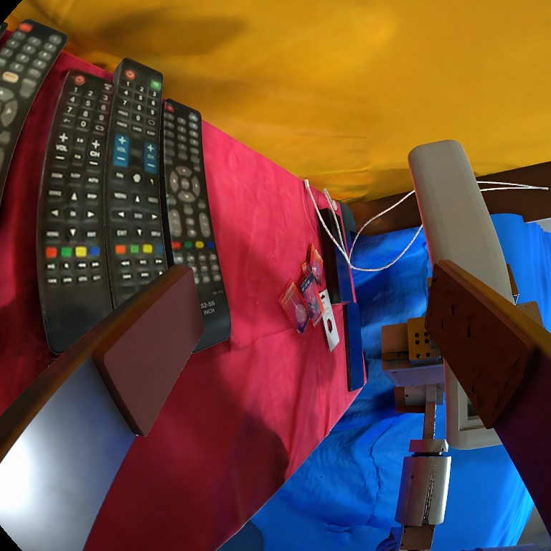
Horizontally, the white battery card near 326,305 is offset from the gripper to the right.
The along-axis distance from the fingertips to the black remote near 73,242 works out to 36 millimetres.
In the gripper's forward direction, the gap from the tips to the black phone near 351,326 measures 368 millimetres.
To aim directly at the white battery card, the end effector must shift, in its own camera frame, down.
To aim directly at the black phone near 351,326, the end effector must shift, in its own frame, down.
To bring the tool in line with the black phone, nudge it right.
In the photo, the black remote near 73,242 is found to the left of the gripper.
